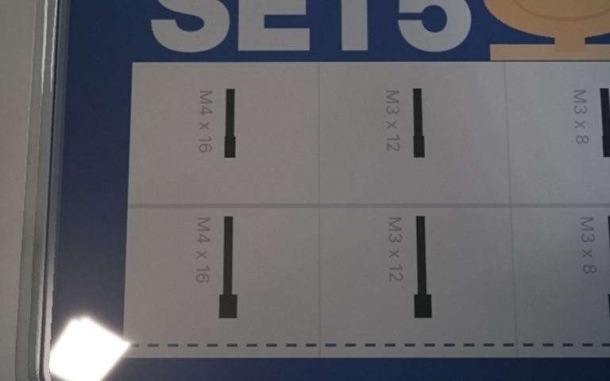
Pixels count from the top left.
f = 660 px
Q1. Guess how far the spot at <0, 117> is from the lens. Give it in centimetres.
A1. 9.7 cm.

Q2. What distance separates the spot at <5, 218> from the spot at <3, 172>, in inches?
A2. 0.3 in.

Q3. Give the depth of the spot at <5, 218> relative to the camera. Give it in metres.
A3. 0.095 m.

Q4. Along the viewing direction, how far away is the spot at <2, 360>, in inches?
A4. 3.7 in.

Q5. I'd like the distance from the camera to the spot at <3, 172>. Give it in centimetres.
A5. 9.6 cm.

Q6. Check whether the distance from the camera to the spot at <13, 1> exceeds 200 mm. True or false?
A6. False.

